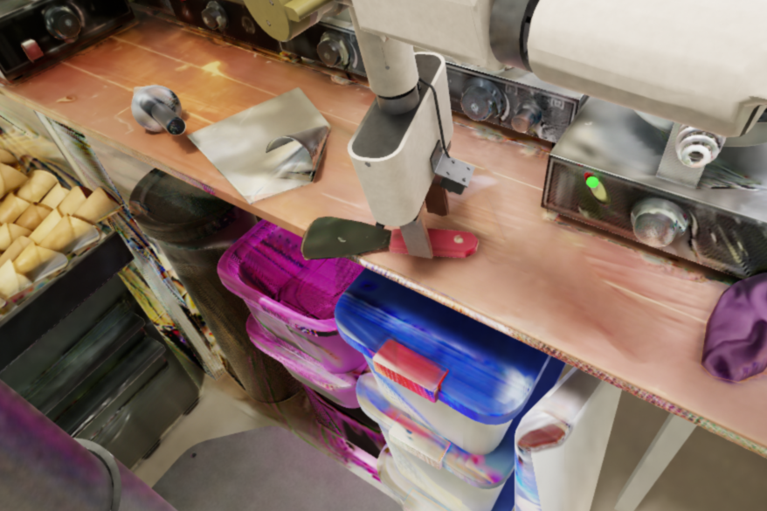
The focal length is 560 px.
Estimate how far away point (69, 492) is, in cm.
47.4
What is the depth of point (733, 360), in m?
0.514
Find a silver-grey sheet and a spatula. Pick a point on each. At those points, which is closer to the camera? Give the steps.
Silver-grey sheet: at (276, 155), depth: about 76.1 cm
Spatula: at (344, 238), depth: about 64.8 cm
Comparison: 64.8 < 76.1
Closer to the camera: spatula
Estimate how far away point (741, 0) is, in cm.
20.7
